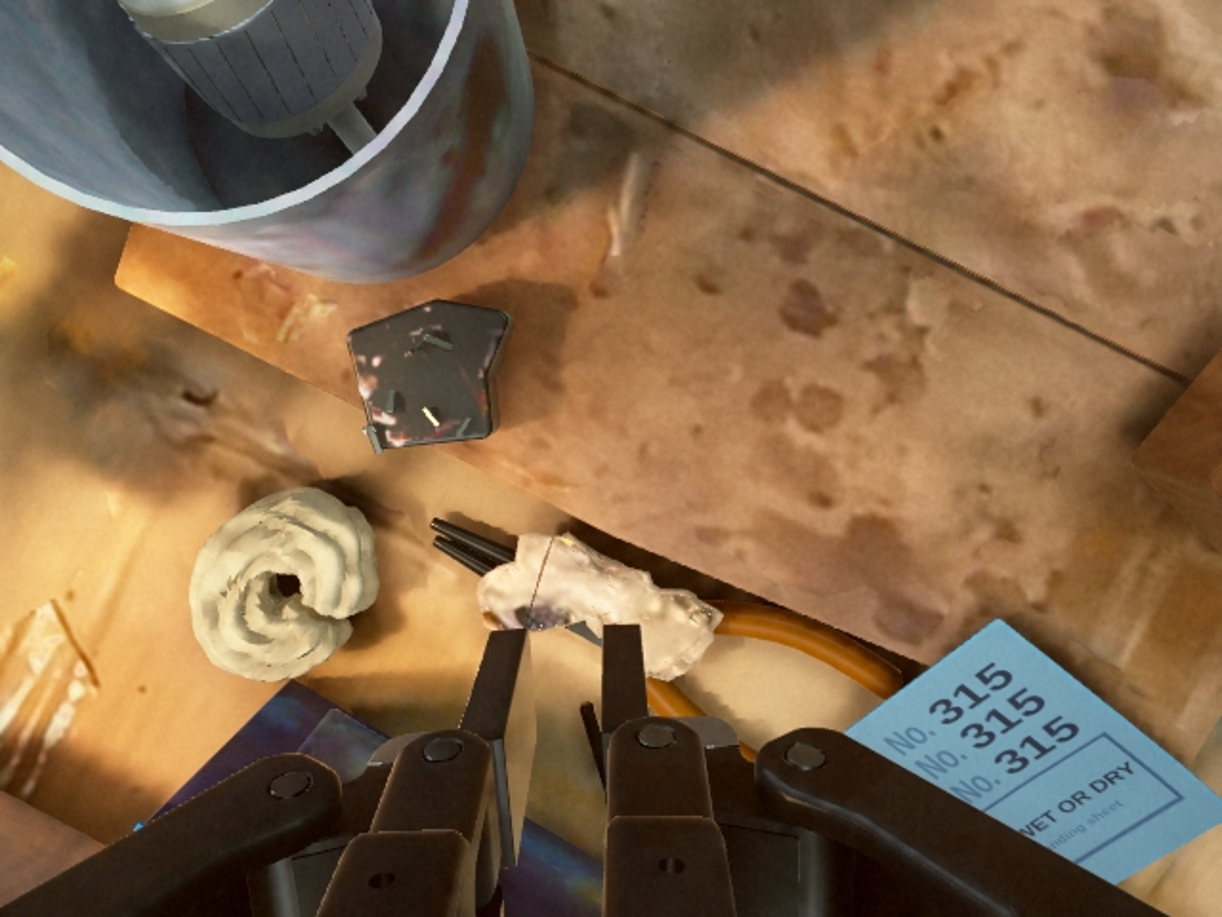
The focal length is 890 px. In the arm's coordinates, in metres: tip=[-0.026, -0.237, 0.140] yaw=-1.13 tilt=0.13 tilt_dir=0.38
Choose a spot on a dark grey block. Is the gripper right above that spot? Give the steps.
Dark grey block: pixel (451, 400)
Going straight down, the gripper lands at: (585, 553)
Error right in the picture ≈ -0.032 m
Error up in the picture ≈ 0.048 m
Picture right, in the arm's axes = (cos(yaw), sin(yaw)) = (cos(-1.13), sin(-1.13)) = (0.427, -0.904)
Picture up, in the arm's axes = (-sin(yaw), cos(yaw)) = (0.904, 0.427)
Move = error right × picture right + error up × picture up = -0.032 × (0.427, -0.904) + 0.048 × (0.904, 0.427) = (0.030, 0.049) m
Target = tip + move = (-0.026, -0.237) + (0.030, 0.049) = (0.004, -0.188) m
Length of the move = √(0.030² + 0.049²) = 0.057 m
Lined up (within 0.02 m)? 0.057 ≥ 0.02, so no
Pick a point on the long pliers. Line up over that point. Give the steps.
Long pliers: pixel (881, 673)
Going straight down, the gripper lands at: (585, 553)
Error right in the picture ≈ 0.090 m
Error up in the picture ≈ -0.044 m
Picture right, in the arm's axes = (cos(yaw), sin(yaw)) = (cos(-1.13), sin(-1.13)) = (0.427, -0.904)
Picture up, in the arm's axes = (-sin(yaw), cos(yaw)) = (0.904, 0.427)
Move = error right × picture right + error up × picture up = 0.090 × (0.427, -0.904) + (-0.044) × (0.904, 0.427) = (-0.001, -0.100) m
Target = tip + move = (-0.026, -0.237) + (-0.001, -0.100) = (-0.027, -0.337) m
Length of the move = √((-0.001)² + (-0.100)²) = 0.100 m
Lined up already (within 0.02 m)? 0.100 ≥ 0.02, so no
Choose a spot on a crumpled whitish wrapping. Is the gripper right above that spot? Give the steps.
Crumpled whitish wrapping: pixel (526, 597)
Going straight down, the gripper lands at: (585, 553)
Error right in the picture ≈ -0.018 m
Error up in the picture ≈ -0.012 m
Picture right, in the arm's axes = (cos(yaw), sin(yaw)) = (cos(-1.13), sin(-1.13)) = (0.427, -0.904)
Picture up, in the arm's axes = (-sin(yaw), cos(yaw)) = (0.904, 0.427)
Move = error right × picture right + error up × picture up = -0.018 × (0.427, -0.904) + (-0.012) × (0.904, 0.427) = (-0.019, 0.011) m
Target = tip + move = (-0.026, -0.237) + (-0.019, 0.011) = (-0.045, -0.226) m
Length of the move = √((-0.019)² + 0.011²) = 0.022 m
Lined up (within 0.02 m)? 0.022 ≥ 0.02, so no
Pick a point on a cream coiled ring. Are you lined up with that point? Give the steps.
Cream coiled ring: pixel (245, 606)
Going straight down, the gripper lands at: (585, 553)
Error right in the picture ≈ -0.100 m
Error up in the picture ≈ -0.010 m
Picture right, in the arm's axes = (cos(yaw), sin(yaw)) = (cos(-1.13), sin(-1.13)) = (0.427, -0.904)
Picture up, in the arm's axes = (-sin(yaw), cos(yaw)) = (0.904, 0.427)
Move = error right × picture right + error up × picture up = -0.100 × (0.427, -0.904) + (-0.010) × (0.904, 0.427) = (-0.052, 0.086) m
Target = tip + move = (-0.026, -0.237) + (-0.052, 0.086) = (-0.078, -0.151) m
Length of the move = √((-0.052)² + 0.086²) = 0.100 m
Lined up (within 0.02 m)? 0.100 ≥ 0.02, so no
